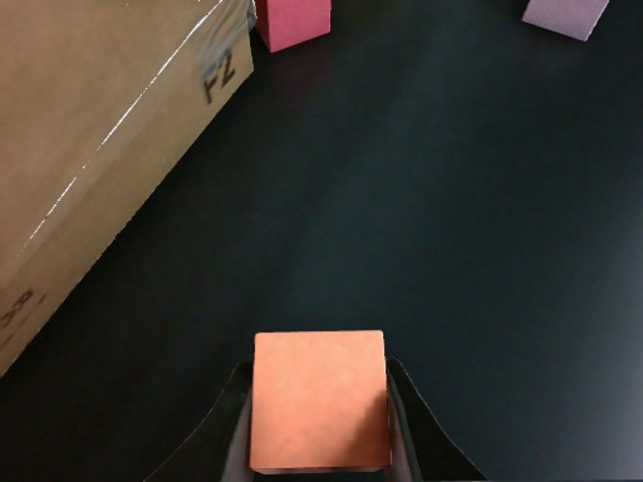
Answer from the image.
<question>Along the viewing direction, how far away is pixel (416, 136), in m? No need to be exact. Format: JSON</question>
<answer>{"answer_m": 0.25}</answer>
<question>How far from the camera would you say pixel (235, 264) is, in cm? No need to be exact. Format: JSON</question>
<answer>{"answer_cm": 22}</answer>
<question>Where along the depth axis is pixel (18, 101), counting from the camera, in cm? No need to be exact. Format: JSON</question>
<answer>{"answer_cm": 14}</answer>
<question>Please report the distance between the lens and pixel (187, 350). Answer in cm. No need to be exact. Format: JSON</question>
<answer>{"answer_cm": 20}</answer>
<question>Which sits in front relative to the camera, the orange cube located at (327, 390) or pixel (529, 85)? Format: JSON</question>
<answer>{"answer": "orange cube located at (327, 390)"}</answer>
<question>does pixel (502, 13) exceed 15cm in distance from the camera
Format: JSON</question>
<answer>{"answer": true}</answer>
